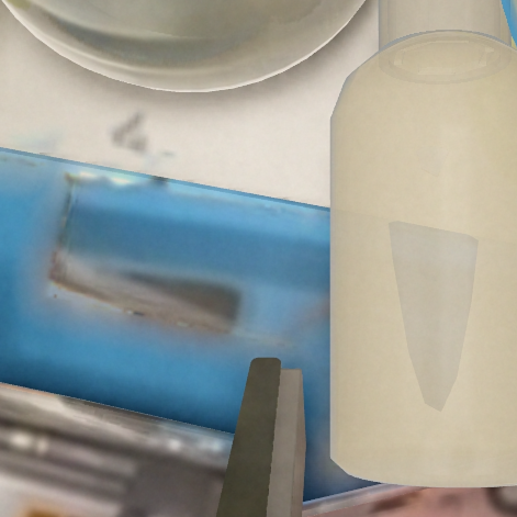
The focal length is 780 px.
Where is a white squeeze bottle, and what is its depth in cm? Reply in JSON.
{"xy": [489, 382], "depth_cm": 10.3}
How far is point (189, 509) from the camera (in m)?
0.13
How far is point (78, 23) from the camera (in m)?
0.12
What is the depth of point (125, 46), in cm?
11.8
